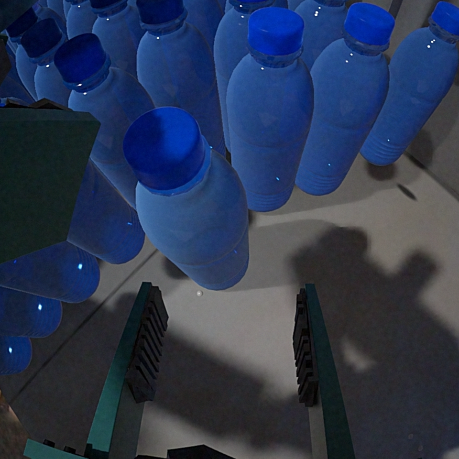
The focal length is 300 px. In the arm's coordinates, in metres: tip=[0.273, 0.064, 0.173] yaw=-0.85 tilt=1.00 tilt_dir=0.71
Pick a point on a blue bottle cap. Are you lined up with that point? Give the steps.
Blue bottle cap: pixel (163, 141)
Where the gripper would land if lowered vertically: (240, 316)
Offset right in the picture ≈ -0.019 m
Offset up in the picture ≈ 0.048 m
Picture right, in the arm's axes = (cos(yaw), sin(yaw)) = (cos(-0.85), sin(-0.85)) = (0.660, -0.751)
Picture up, in the arm's axes = (-sin(yaw), cos(yaw)) = (0.751, 0.660)
Move = offset right × picture right + offset up × picture up = -0.019 × (0.660, -0.751) + 0.048 × (0.751, 0.660) = (0.024, 0.046) m
Target = tip + move = (0.273, 0.064) + (0.024, 0.046) = (0.297, 0.110) m
Distance to move = √(0.024² + 0.046²) = 0.052 m
Lined up (within 0.02 m)? 0.052 ≥ 0.02, so no
